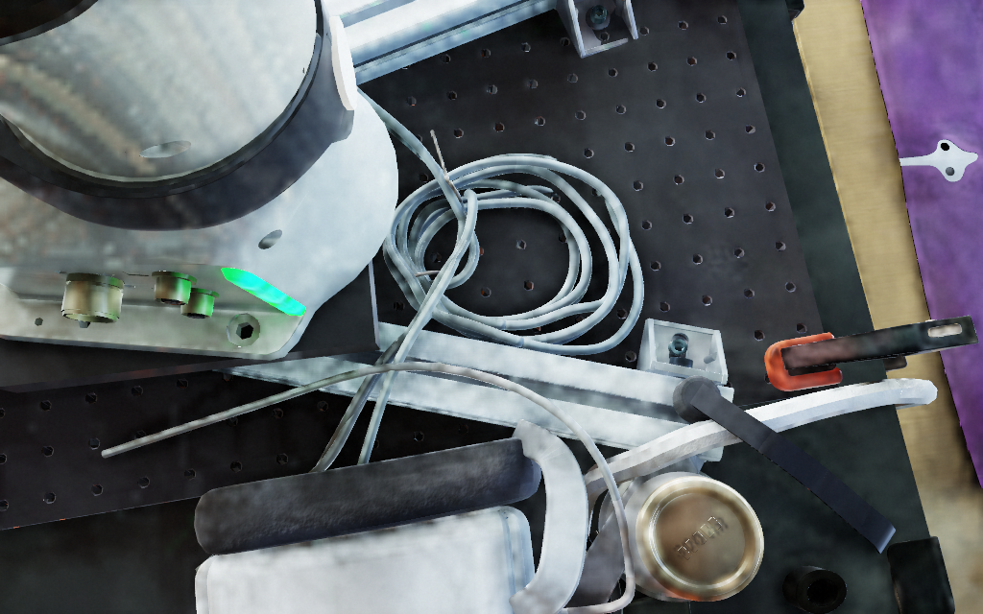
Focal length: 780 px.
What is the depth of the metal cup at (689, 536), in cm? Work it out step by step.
True size ≈ 6.2 cm
Opposite edges: (628, 545), (761, 527)
Size in the image = √((761 − 628)² + (545 − 527)²) = 134 px
Depth = focal length × true size / size in the image = 780 × 6.2 / 134 = 36.1 cm
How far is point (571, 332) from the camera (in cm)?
42.4
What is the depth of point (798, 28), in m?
0.605
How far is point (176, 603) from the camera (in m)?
0.425
